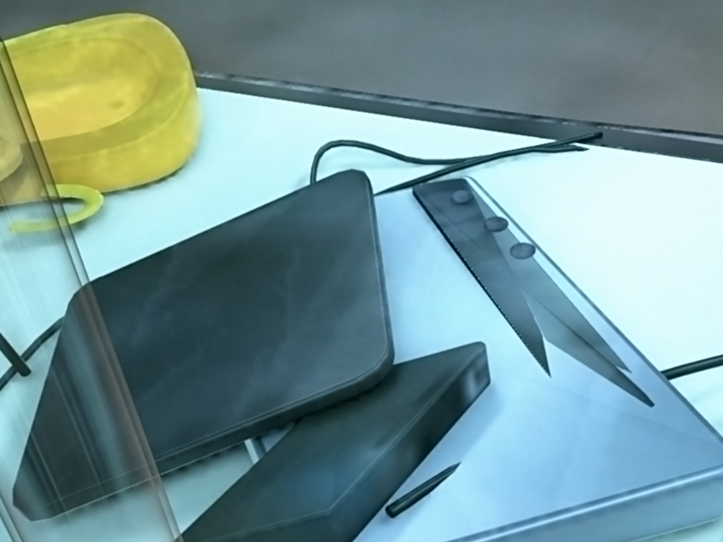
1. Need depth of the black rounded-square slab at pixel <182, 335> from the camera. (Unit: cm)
43 cm.
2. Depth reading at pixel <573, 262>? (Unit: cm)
48 cm.
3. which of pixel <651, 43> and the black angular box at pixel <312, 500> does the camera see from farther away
Pixel <651, 43>.
